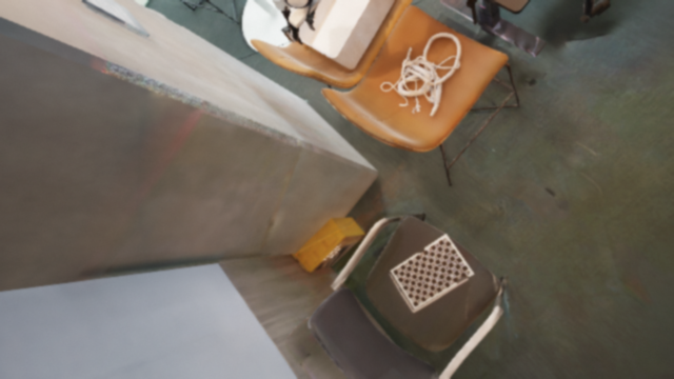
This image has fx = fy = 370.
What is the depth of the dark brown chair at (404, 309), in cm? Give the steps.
Actual size ≈ 55.3 cm
Edge pixels: (345, 265), (466, 355)
Size in pixels = √((466 − 345)² + (355 − 265)²) = 151 px
Depth = focal length × actual size / size in pixels = 370 × 55.3 / 151 = 135.5 cm
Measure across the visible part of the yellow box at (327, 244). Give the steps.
Actual size ≈ 40.9 cm
Edge pixels: (305, 266), (354, 220)
Size in pixels = √((354 − 305)² + (266 − 220)²) = 67 px
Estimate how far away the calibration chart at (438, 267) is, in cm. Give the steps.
Actual size ≈ 29.5 cm
Edge pixels: (403, 291), (460, 253)
Size in pixels = √((460 − 403)² + (291 − 253)²) = 69 px
Depth = focal length × actual size / size in pixels = 370 × 29.5 / 69 = 158.2 cm
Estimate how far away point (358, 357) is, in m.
1.343
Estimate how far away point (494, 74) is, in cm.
126.9
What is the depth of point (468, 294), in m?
1.500
